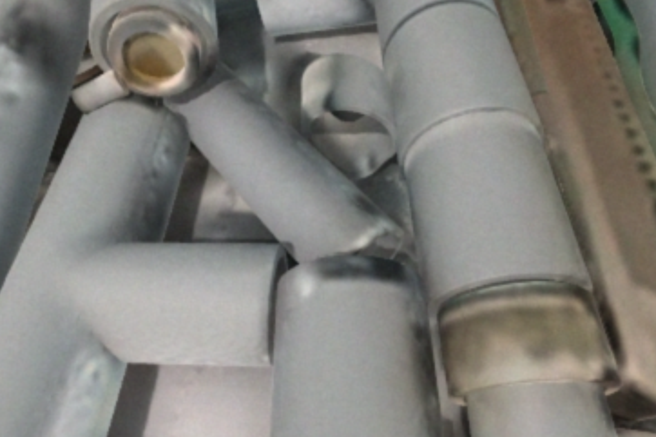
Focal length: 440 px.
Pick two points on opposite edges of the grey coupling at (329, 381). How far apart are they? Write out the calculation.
Actual span ≈ 2.6 cm
Opposite edges: (272, 381), (436, 381)
Span in the image = 436 - 272 = 164 px
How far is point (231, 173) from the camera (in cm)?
10.1
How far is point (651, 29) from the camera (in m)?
0.10
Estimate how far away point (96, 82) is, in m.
0.09
